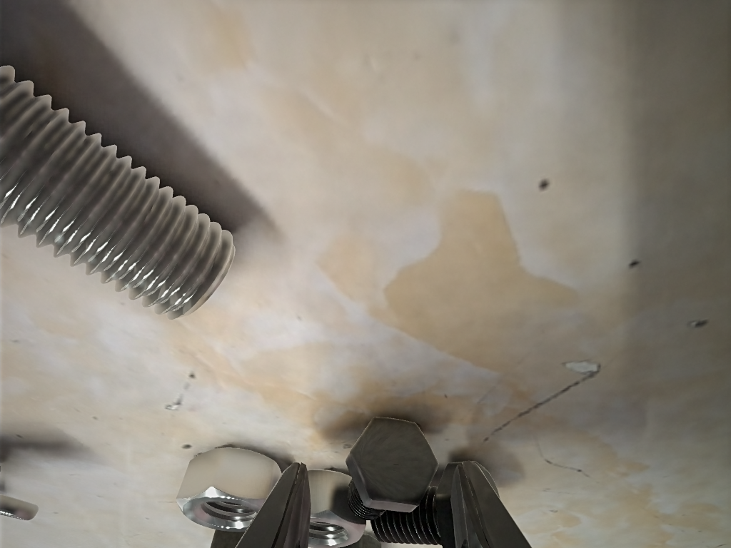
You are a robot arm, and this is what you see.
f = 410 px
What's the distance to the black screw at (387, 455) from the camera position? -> 9 centimetres
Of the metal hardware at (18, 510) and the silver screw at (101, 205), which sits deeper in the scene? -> The metal hardware
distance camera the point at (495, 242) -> 7 centimetres
